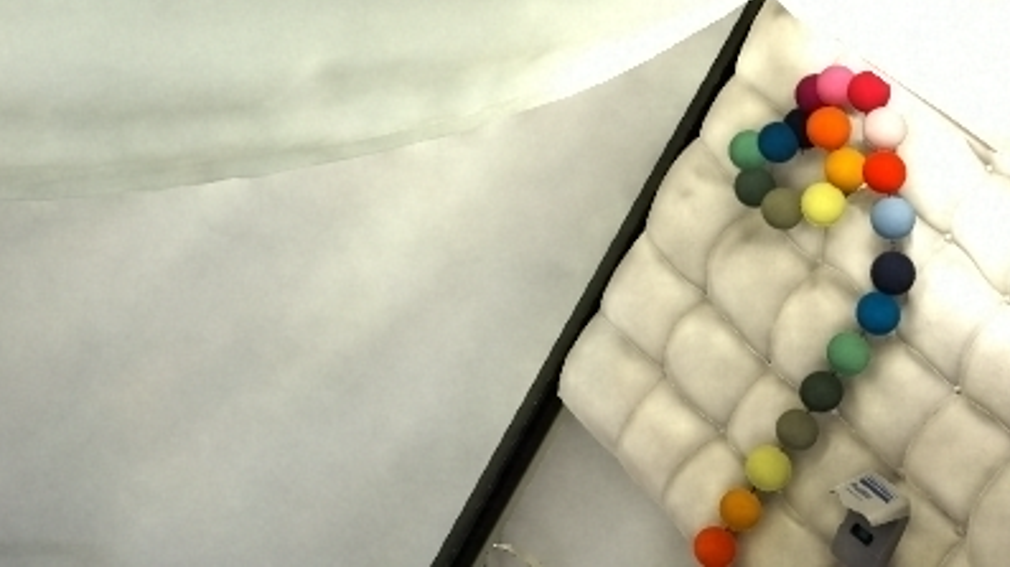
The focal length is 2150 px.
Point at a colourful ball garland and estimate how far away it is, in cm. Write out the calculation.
Pixel: (830, 128)
Edge pixels: (812, 74), (825, 225)
Span in pixels = √((825 − 812)² + (225 − 74)²) = 152 px
True span ≈ 10.3 cm
Distance = focal length × true span / span in pixels = 2150 × 10.3 / 152 = 145.7 cm
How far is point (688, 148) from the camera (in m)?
1.539
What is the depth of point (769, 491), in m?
1.445
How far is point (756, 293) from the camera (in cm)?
146.3
